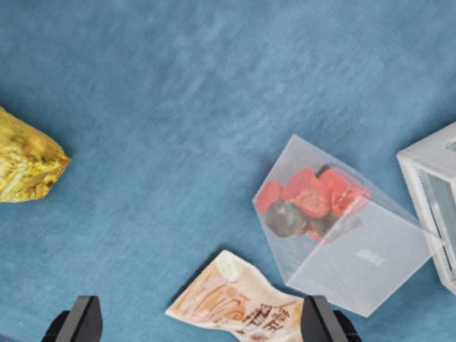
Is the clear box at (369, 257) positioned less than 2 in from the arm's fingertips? no
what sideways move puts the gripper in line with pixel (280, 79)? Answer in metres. right by 0.071 m
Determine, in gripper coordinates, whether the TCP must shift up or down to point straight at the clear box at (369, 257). down
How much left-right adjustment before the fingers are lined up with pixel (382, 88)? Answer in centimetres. right by 16.9 cm
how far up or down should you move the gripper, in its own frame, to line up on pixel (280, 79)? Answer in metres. up by 0.081 m
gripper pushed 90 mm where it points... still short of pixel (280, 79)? yes
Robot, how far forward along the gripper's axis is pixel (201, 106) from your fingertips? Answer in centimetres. around 16.6 cm
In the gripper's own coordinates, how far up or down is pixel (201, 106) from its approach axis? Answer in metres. up by 0.058 m
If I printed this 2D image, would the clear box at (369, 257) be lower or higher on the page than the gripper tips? higher
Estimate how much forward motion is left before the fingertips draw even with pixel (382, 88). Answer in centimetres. around 18.1 cm
